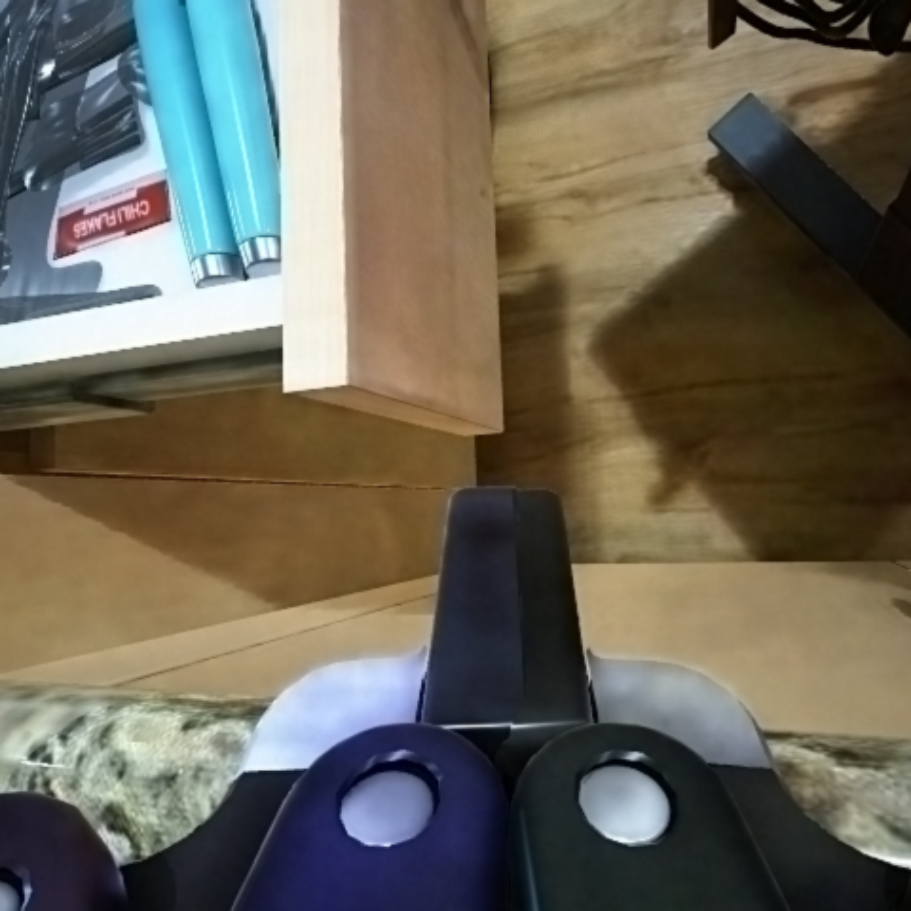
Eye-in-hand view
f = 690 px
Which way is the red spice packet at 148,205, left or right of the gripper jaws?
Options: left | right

left

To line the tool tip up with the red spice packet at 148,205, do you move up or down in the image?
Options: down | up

up

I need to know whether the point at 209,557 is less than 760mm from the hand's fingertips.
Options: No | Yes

Yes

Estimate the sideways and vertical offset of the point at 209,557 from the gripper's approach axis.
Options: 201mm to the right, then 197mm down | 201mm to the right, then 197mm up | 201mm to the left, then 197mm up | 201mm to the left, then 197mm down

201mm to the left, then 197mm down

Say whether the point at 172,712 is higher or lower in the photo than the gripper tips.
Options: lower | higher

lower

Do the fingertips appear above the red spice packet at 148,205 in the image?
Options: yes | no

no

